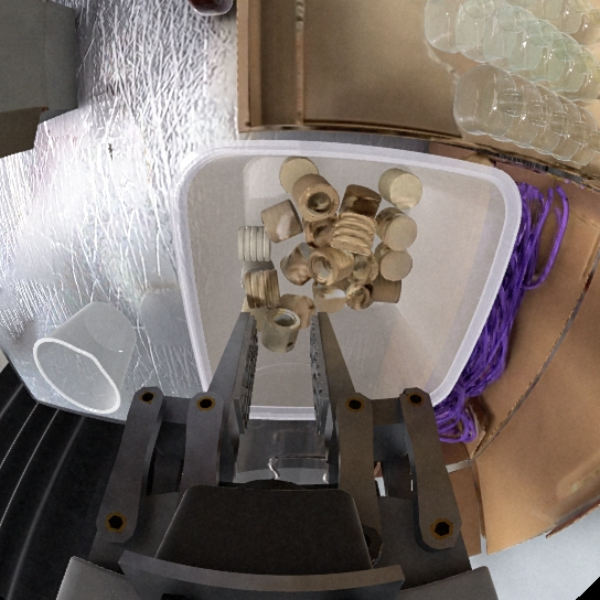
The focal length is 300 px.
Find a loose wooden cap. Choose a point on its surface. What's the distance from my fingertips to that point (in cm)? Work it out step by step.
Where the fingertips would meet: pixel (283, 335), depth ≈ 14.3 cm
Loose wooden cap: pixel (274, 332), depth ≈ 14.6 cm
Forward = object depth - fingertip depth = 14.6 - 14.3 = 0.3 cm
Right of the fingertips ≈ -0.5 cm
Down from the fingertips ≈ -0.1 cm
Total distance = √(forward² + right² + down²) = √(0.3² + (-0.5)² + (-0.1)²) = 0.6 cm
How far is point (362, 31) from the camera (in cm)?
11.3
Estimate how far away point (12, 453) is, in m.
0.51
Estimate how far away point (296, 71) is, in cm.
12.5
